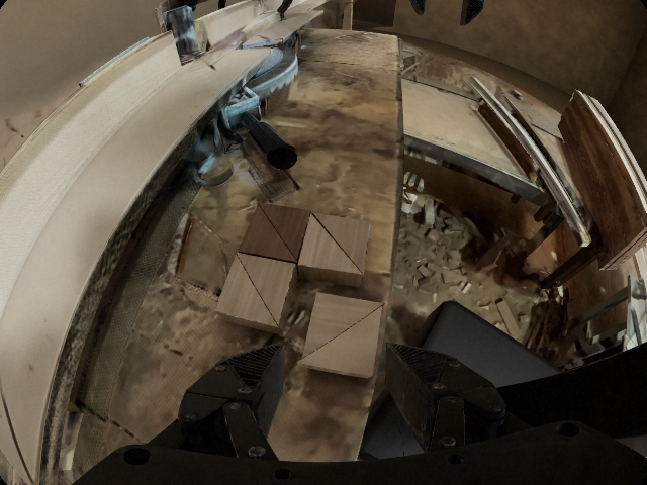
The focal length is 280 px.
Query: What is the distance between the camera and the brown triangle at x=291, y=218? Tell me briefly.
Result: The brown triangle at x=291, y=218 sits about 23.0 cm away.
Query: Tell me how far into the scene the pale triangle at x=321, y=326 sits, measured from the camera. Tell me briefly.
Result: Roughly 18.1 cm from the viewpoint.
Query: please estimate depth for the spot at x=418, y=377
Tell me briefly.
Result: It's about 9.1 cm away.
